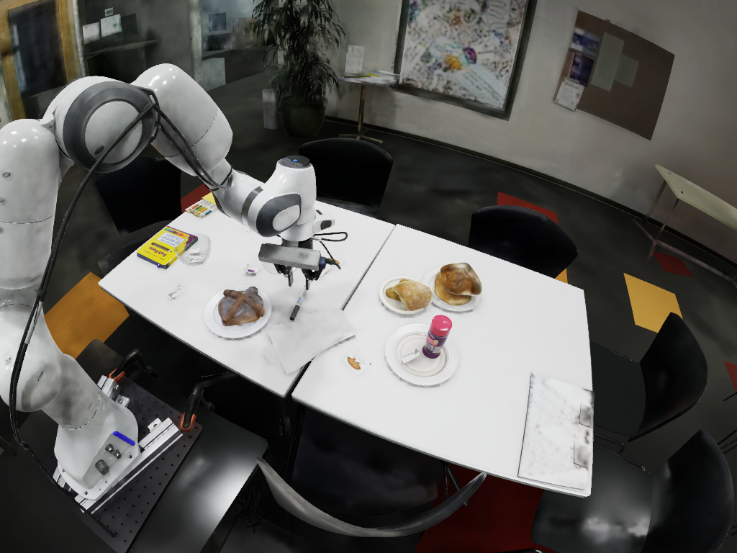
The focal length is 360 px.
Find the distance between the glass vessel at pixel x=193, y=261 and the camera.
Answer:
100.5 cm
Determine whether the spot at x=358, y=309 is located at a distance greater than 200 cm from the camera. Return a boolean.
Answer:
False
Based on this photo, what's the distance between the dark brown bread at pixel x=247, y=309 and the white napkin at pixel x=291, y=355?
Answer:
17.6 cm
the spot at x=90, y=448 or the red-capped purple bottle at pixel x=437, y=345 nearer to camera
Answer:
The spot at x=90, y=448
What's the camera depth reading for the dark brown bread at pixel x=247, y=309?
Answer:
90.5 cm
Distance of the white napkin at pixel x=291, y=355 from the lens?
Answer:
84.8 cm
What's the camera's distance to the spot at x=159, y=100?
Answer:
35.3 cm
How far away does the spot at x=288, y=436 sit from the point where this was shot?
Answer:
137.4 cm
